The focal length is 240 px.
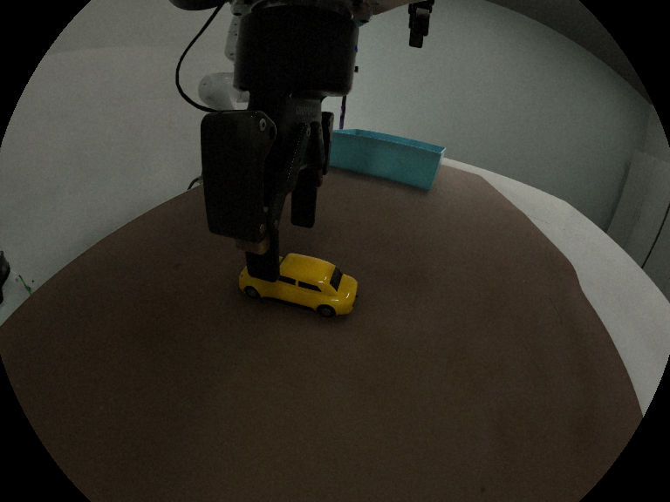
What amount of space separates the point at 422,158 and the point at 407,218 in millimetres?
217

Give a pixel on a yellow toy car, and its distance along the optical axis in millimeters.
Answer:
[308, 294], 196 millimeters

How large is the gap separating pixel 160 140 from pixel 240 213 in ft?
3.832

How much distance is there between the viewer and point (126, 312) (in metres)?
0.166

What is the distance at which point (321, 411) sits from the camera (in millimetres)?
131

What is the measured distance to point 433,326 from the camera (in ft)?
0.657

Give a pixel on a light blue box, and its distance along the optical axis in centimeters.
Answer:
(410, 167), 54.1 centimeters

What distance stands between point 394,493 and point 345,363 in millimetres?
101

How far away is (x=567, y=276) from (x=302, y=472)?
1.547 ft

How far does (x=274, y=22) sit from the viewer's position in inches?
3.04

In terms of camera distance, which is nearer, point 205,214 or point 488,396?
point 488,396

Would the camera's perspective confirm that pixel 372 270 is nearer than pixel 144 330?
No

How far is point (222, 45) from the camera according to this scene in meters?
0.907

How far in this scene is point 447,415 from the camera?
0.128 metres

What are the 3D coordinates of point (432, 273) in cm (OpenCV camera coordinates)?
(11.5, 2.6, 26.9)

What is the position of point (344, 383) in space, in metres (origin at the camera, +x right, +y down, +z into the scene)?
(0.006, 0.092, 0.151)

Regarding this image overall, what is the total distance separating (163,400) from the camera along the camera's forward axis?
0.114 metres

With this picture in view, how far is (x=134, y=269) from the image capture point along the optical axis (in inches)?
8.51

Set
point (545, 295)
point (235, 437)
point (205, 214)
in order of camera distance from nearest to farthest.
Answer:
point (235, 437)
point (545, 295)
point (205, 214)
